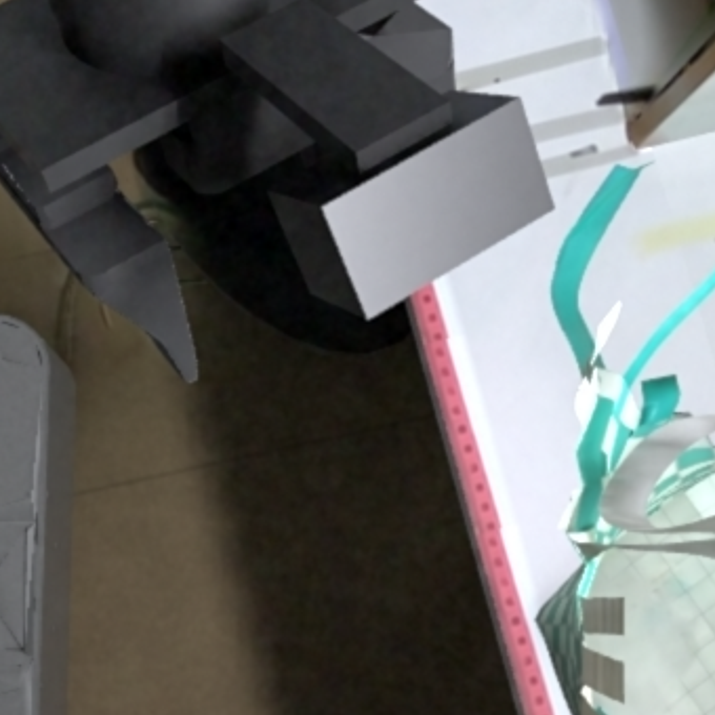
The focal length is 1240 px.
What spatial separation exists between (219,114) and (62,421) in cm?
98.6

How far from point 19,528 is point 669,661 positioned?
669 mm

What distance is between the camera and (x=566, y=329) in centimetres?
51.6

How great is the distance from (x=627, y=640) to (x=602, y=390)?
0.19 meters

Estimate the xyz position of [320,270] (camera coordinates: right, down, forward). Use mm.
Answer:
(-7, -16, 226)

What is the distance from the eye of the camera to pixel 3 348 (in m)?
1.13

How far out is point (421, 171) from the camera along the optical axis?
21.6cm

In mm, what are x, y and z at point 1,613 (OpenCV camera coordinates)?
(-319, 229, 1091)

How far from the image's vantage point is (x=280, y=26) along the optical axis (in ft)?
0.80

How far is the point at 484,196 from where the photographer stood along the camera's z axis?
0.22 metres

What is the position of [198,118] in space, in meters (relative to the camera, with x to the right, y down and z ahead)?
(-0.034, -0.050, 0.264)

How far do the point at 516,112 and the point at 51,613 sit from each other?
1022 millimetres

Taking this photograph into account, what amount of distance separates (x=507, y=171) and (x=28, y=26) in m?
0.13

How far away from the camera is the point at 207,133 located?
0.876 feet

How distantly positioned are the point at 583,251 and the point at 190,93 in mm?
322

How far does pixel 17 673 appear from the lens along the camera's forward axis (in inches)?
42.71

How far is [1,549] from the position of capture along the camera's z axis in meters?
1.10

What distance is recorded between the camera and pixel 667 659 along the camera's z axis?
62.1 cm
